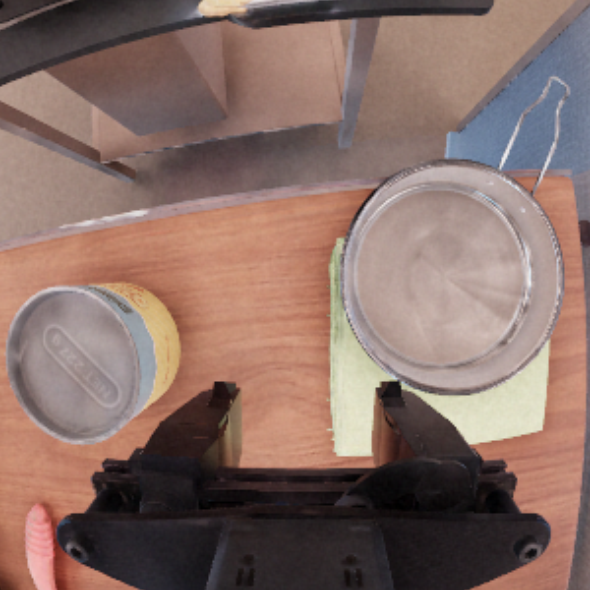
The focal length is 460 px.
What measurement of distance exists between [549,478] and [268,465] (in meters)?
0.157

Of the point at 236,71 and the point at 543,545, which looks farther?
the point at 236,71

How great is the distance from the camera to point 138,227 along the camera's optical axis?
8.68 inches

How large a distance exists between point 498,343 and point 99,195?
953mm

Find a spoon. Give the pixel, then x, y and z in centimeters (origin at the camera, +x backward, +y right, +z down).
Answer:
[40, 528], at (-22.1, -15.4, 13.8)

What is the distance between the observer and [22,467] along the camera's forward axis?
0.233 meters

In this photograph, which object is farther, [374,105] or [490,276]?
[374,105]

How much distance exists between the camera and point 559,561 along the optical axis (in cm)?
21.7

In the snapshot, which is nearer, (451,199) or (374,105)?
(451,199)

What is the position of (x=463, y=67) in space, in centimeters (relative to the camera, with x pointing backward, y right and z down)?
(-89.0, 36.9, -50.9)

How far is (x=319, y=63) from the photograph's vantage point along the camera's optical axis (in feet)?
2.417

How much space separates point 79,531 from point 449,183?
196mm

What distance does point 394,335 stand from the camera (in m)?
0.207

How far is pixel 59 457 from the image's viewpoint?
0.230 metres

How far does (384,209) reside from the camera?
0.205 metres

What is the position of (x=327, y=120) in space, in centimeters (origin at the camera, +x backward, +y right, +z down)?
(-74.2, 5.3, -29.6)

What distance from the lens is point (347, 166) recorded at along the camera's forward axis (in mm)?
917

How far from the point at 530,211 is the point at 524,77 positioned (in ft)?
1.655

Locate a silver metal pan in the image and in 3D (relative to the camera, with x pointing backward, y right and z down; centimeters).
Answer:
(429, 258), at (-20.4, 6.2, -1.7)
